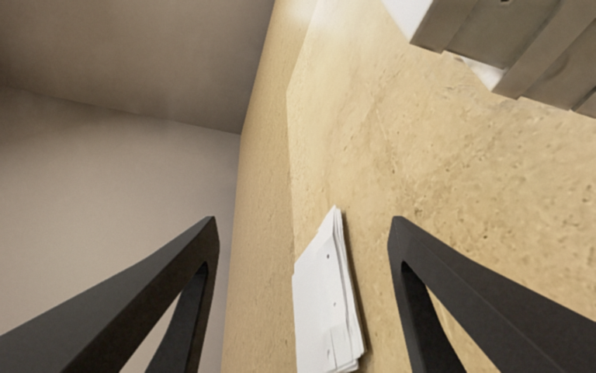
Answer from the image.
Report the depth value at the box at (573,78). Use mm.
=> 229 millimetres
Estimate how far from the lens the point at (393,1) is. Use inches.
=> 9.1 inches
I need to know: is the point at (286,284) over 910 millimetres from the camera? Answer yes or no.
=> Yes
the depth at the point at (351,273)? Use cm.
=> 69.7 centimetres
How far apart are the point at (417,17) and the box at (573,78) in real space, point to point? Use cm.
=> 13.0 centimetres
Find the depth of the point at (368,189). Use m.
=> 0.694 metres
